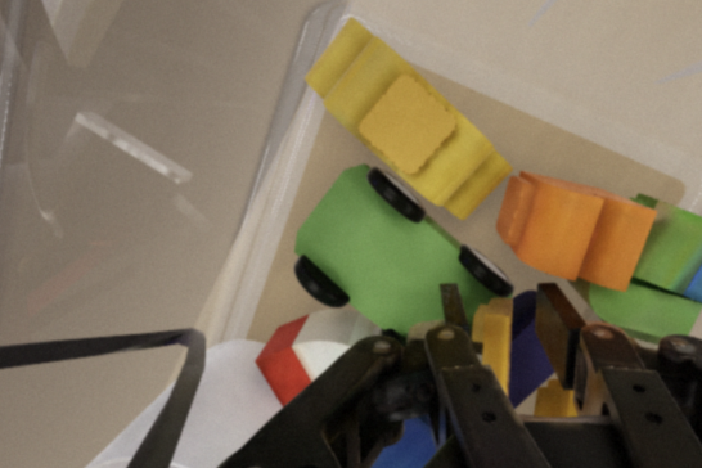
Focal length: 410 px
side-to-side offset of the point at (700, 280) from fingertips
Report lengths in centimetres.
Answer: right by 8.4
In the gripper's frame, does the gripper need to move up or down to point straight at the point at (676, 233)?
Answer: up
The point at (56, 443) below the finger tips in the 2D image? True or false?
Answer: True.
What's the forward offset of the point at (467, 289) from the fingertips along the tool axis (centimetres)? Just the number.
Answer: 1.7
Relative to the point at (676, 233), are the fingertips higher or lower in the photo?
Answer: Lower.
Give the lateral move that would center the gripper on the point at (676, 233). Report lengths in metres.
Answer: right by 0.072
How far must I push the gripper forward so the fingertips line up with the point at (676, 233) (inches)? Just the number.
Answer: 0.4
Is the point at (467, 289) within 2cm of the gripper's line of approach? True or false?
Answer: True.
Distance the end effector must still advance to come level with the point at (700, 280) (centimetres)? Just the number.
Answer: 1.0
